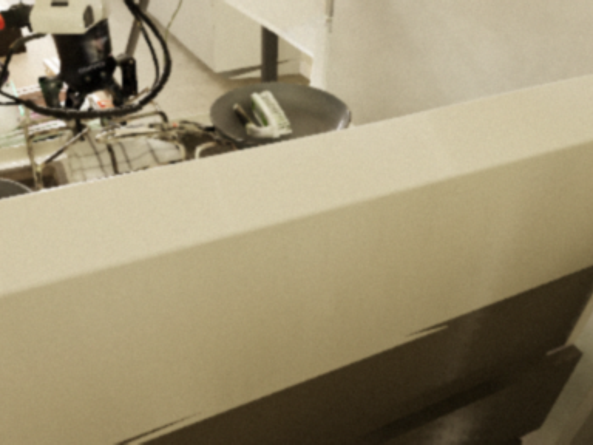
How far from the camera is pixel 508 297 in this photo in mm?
490

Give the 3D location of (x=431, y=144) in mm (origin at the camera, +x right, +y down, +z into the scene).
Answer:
(91, -53, 375)

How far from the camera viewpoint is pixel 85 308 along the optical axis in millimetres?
286

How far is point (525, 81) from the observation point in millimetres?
639

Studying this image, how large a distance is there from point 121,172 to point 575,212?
578 mm

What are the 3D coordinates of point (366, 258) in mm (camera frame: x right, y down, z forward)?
(47, 24, 369)

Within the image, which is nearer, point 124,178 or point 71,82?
point 124,178

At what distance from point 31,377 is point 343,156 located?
22.3 cm

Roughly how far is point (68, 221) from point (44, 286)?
1.50 inches

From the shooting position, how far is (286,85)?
2.913 feet

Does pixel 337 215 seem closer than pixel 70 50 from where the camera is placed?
Yes

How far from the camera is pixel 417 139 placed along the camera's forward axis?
375 mm

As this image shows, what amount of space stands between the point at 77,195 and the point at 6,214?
0.036 m

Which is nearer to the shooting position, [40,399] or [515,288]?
[40,399]

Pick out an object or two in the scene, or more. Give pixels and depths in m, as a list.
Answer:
- grate [31, 156]: 0.798 m

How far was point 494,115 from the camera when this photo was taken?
1.335 feet

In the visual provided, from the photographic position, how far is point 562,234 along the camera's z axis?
0.470m

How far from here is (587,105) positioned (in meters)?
0.436
